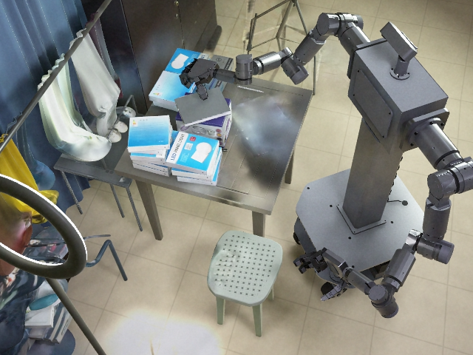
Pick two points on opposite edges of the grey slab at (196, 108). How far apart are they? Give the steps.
Physical span ≈ 20.9 cm
Edges: (179, 113), (225, 100)
Span in pixels = sqrt((225 - 179)^2 + (113 - 100)^2) = 48 px
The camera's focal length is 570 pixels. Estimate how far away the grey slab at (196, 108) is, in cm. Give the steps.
Depth = focal length * physical span / span in pixels = 570 * 20.9 / 48 = 248.2 cm
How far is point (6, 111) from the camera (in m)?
2.457
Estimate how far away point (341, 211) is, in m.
2.645
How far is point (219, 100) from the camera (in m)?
2.473
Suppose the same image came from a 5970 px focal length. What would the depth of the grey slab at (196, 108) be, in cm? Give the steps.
Depth = focal length * physical span / span in pixels = 5970 * 20.9 / 48 = 2599.4 cm
